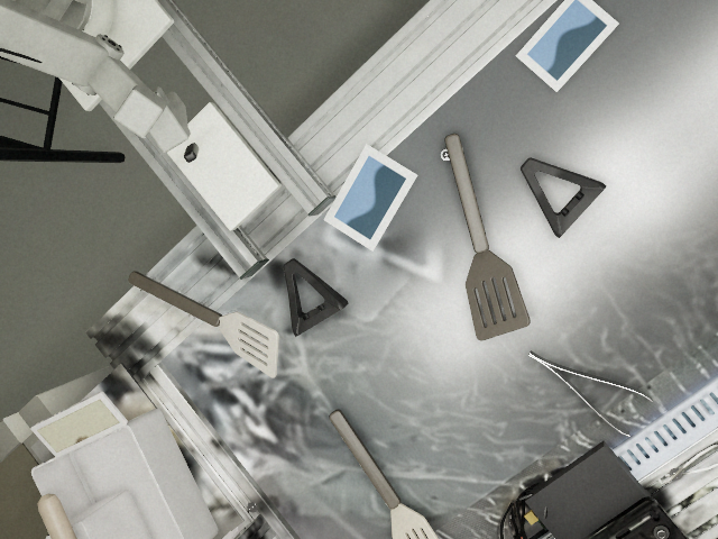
Looking at this photo, would you say pixel 699,126 is nearer to the camera than the turner located at 232,337?
yes
If you stretched a string from the beige cylinder located at 47,506 straight to pixel 233,523, how long would it be (millimetres)?
211 mm
what depth is the beige cylinder located at 47,506 at
In millimetres, please.
875 mm
Which one is more in the foreground, pixel 140,335 or pixel 557,483?
pixel 557,483
Range to the picture card located at 362,212 (millimetres)?
864 mm
From where the camera sits, does pixel 668,344 lie nearer than pixel 233,523?
yes
Checking: how far is pixel 375,257 from my camera right now (millimetres)?
870 mm
What distance is pixel 699,510 from the camera at (millimetres)?
810 mm
